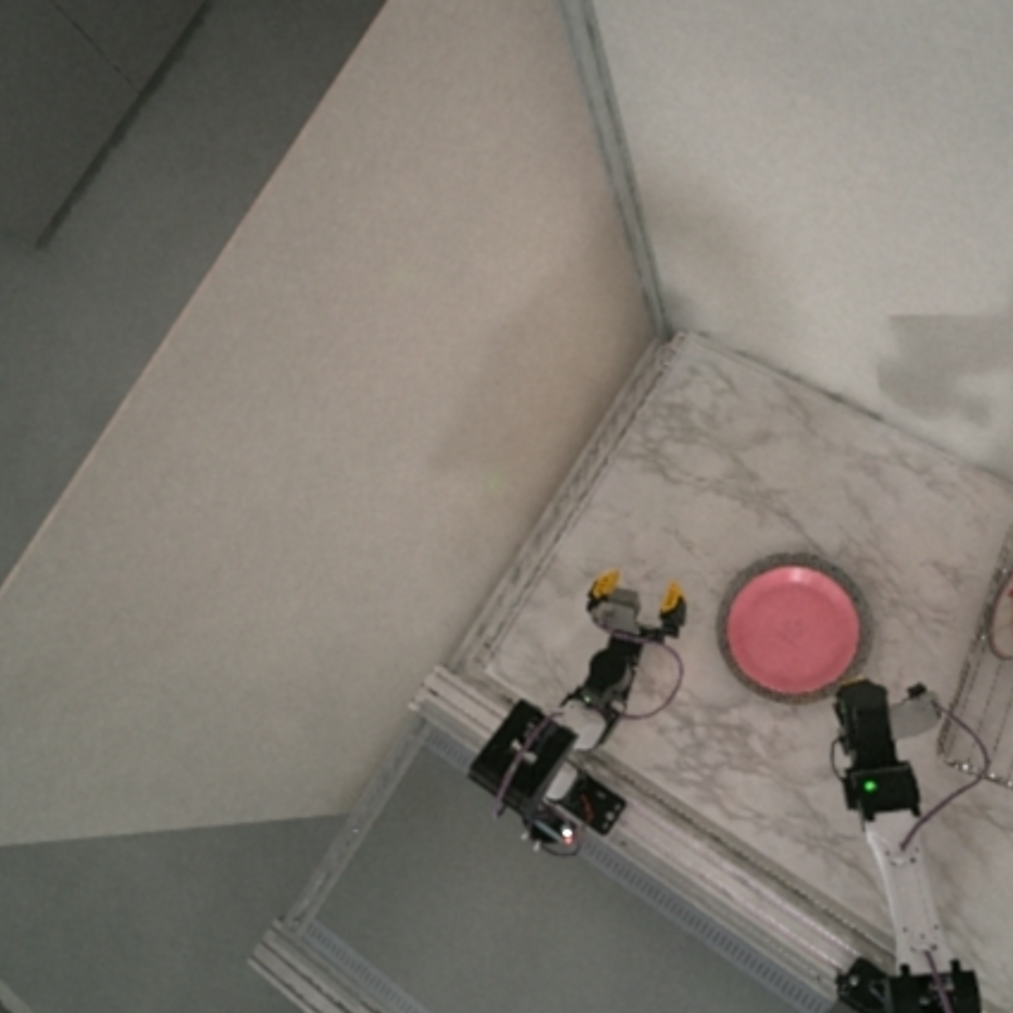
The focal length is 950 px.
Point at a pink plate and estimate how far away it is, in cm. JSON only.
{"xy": [811, 623], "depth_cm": 150.8}
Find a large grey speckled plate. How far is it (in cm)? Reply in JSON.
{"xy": [859, 599], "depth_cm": 150.3}
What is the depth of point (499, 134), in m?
1.04
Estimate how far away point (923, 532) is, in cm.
153.3
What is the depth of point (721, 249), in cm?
135.8
